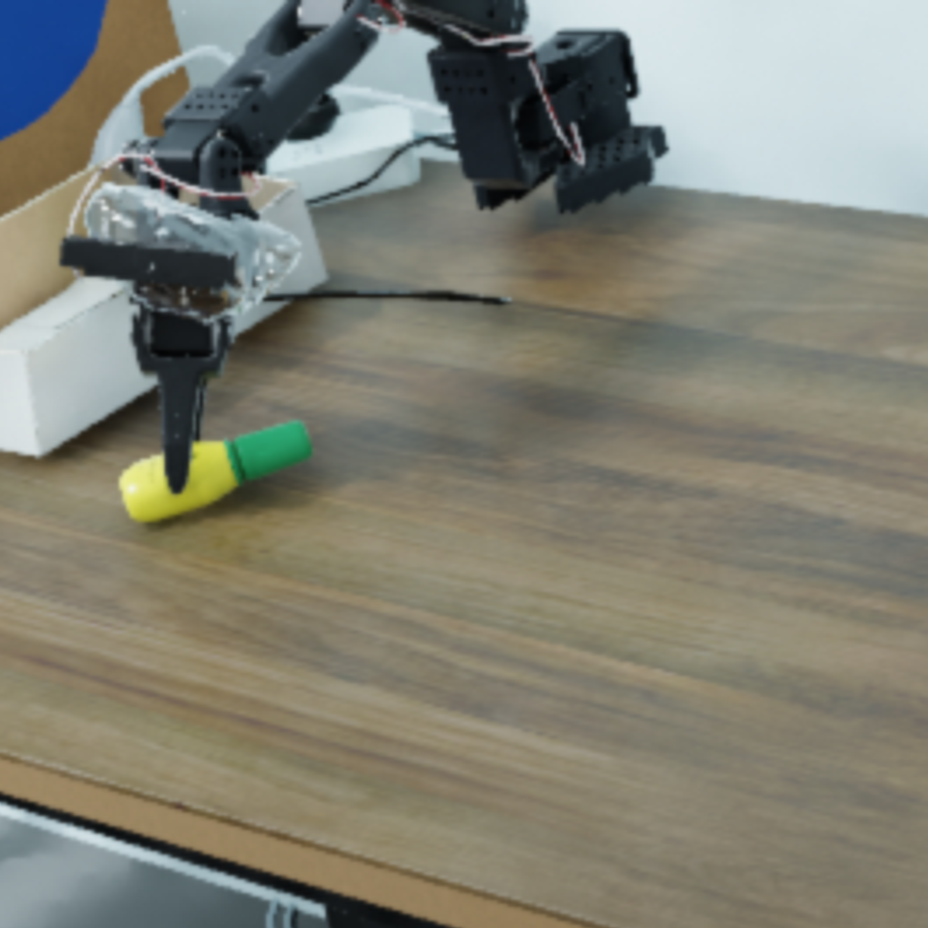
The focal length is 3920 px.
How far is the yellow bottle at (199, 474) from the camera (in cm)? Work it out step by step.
Real span ≈ 6.3 cm
Endpoints: (122, 500), (241, 460)
Apparent span = √((241 − 122)² + (500 − 460)²) = 126 px
Distance = focal length × real span ÷ apparent span = 3920 × 6.3 ÷ 126 = 196.0 cm
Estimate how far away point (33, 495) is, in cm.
206.1
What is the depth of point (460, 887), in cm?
159.9
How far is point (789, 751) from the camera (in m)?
1.628
